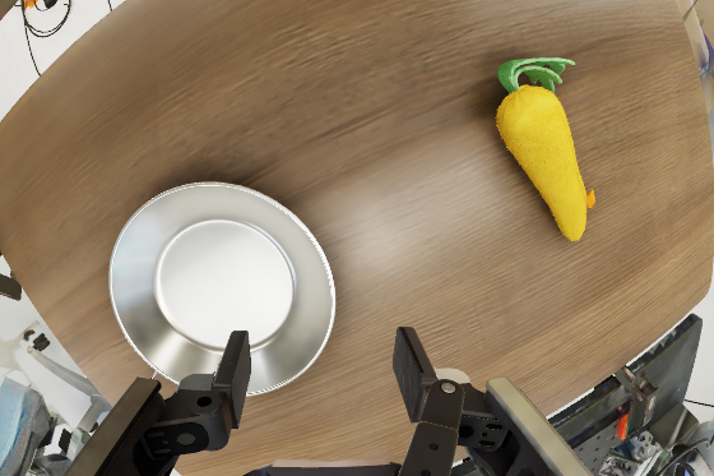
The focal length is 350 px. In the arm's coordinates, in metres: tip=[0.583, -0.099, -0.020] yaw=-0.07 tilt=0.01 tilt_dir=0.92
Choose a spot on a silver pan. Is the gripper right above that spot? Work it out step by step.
Silver pan: pixel (209, 257)
Spot straight below the gripper: (318, 295)
Gap right in the picture ≈ -0.065 m
Gap up in the picture ≈ 0.017 m
Picture right, in the arm's axes = (cos(yaw), sin(yaw)) = (cos(-0.07), sin(-0.07)) = (0.998, -0.070)
Picture up, in the arm's axes = (-sin(yaw), cos(yaw)) = (0.070, 0.998)
Move = gap right × picture right + gap up × picture up = -0.065 × (0.998, -0.070) + 0.017 × (0.070, 0.998) = (-0.064, 0.022) m
Target = tip + move = (0.583, -0.099) + (-0.064, 0.022) = (0.519, -0.077) m
Length of the move = √((-0.064)² + 0.022²) = 0.068 m
Lined up (within 0.02 m)? 0.068 ≥ 0.02, so no
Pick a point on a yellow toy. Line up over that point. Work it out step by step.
Yellow toy: pixel (542, 153)
Spot straight below the gripper: (318, 295)
Gap right in the picture ≈ 0.119 m
Gap up in the picture ≈ 0.090 m
Picture right, in the arm's axes = (cos(yaw), sin(yaw)) = (cos(-0.07), sin(-0.07)) = (0.998, -0.070)
Picture up, in the arm's axes = (-sin(yaw), cos(yaw)) = (0.070, 0.998)
Move = gap right × picture right + gap up × picture up = 0.119 × (0.998, -0.070) + 0.090 × (0.070, 0.998) = (0.125, 0.081) m
Target = tip + move = (0.583, -0.099) + (0.125, 0.081) = (0.708, -0.018) m
Length of the move = √(0.125² + 0.081²) = 0.149 m
Already lined up (within 0.02 m)? 0.149 ≥ 0.02, so no
